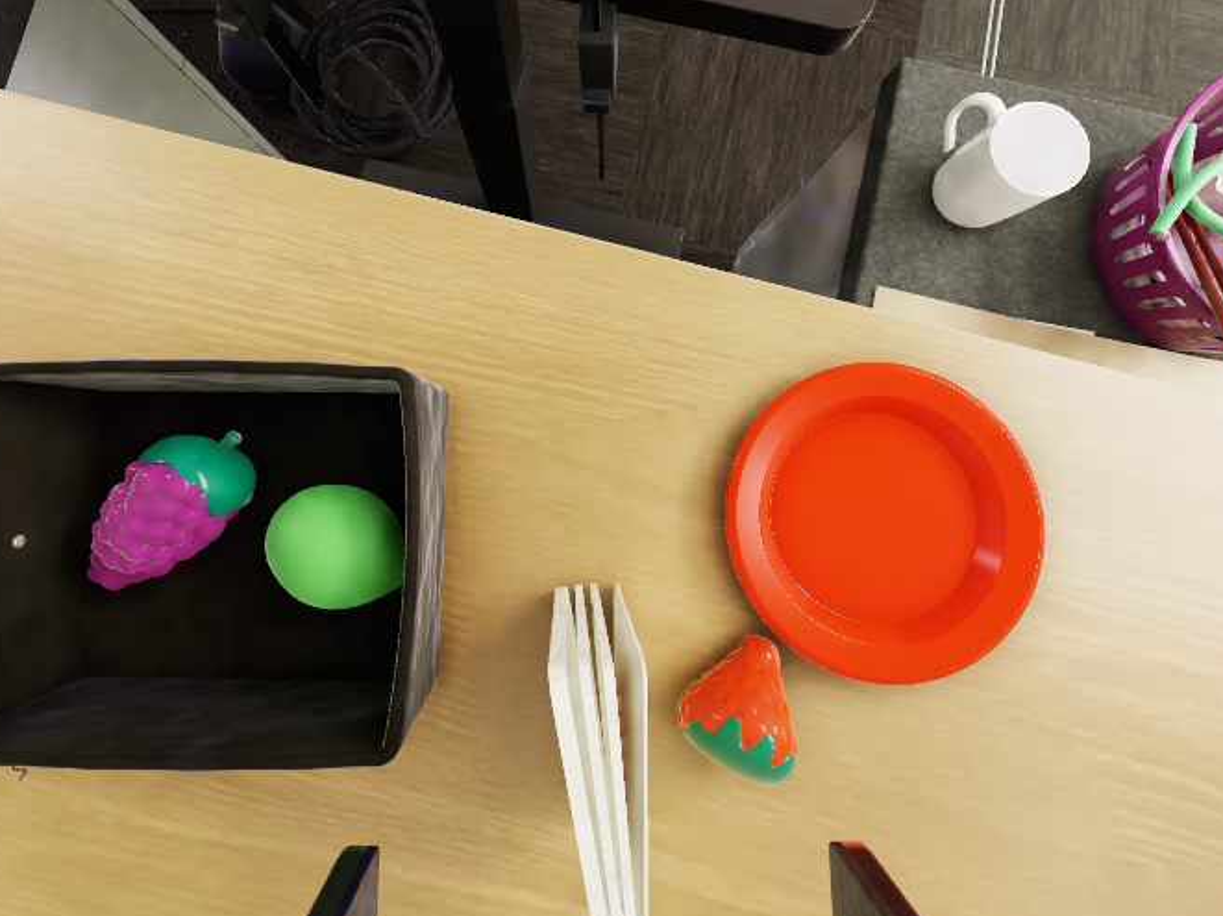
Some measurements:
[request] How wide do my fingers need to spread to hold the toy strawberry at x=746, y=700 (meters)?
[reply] 0.044 metres
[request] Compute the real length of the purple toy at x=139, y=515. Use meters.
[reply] 0.082 metres
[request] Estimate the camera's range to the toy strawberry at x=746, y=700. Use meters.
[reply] 0.215 metres
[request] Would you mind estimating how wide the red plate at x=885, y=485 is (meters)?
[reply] 0.138 metres
